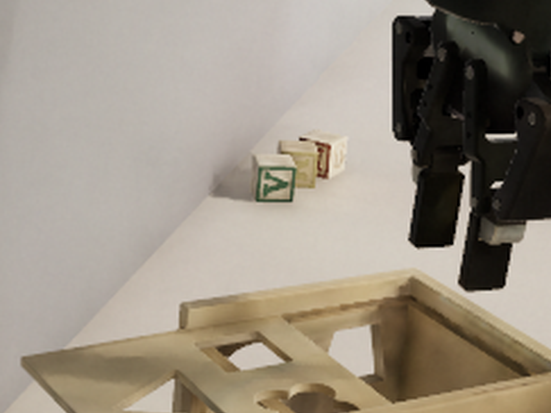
The surface at column 400, row 216 and the wooden block near column 266, row 169 sit about 11 cm from each other.
A string stretched from the surface at column 182, row 135 to the surface at column 436, row 230 would measure 50 cm.
The surface at column 187, row 169 and the surface at column 357, row 155 sit about 24 cm from each other.
The wooden block near column 266, row 169 has a depth from the camera of 146 cm.
From the surface at column 286, row 264 to the surface at column 320, row 17 it is 48 cm.
The distance between the lens and the surface at column 286, row 264 is 135 cm.
Comparing the surface at column 436, row 230 and the surface at column 357, row 155, the more distant object is the surface at column 357, row 155.
